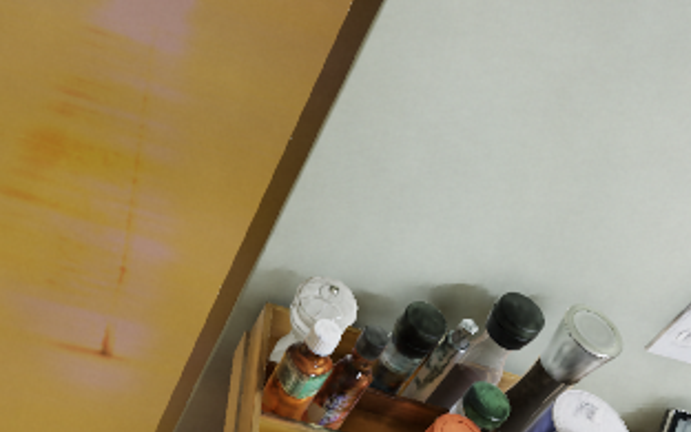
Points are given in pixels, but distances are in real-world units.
Q1. Report the point-to-point distance between point (534, 103) and point (532, 235). Tell me briefly.
A1. Roughly 0.158 m in a straight line.

Q2. Of the two, point (630, 351) and point (417, 114), which one is farther back? Answer in a sentence.
A2. I think point (630, 351).

Q3. I need the actual distance from point (623, 388) to point (630, 351), not the on-screen one. Tell me briefly.
A3. Roughly 0.070 m in a straight line.

Q4. Tell me the distance from the viewpoint to point (534, 103). Answer in a sentence.
A4. It's about 0.716 m away.

Q5. Can you tell me whether point (351, 131) or point (623, 388) is closer to the camera? Answer in a sentence.
A5. Point (351, 131) is in front.

Q6. what is distance of point (313, 269) to the camera
Answer in a sentence.
A6. I'd say 0.854 m.

